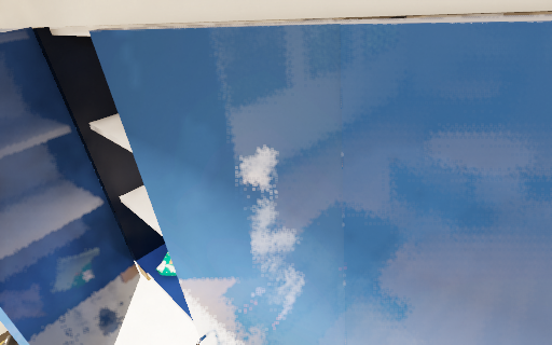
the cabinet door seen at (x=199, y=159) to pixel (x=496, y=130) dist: 32.0 centimeters.
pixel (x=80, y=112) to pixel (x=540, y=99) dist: 101.7 centimeters.
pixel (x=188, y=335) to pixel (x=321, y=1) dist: 172.3 centimeters.
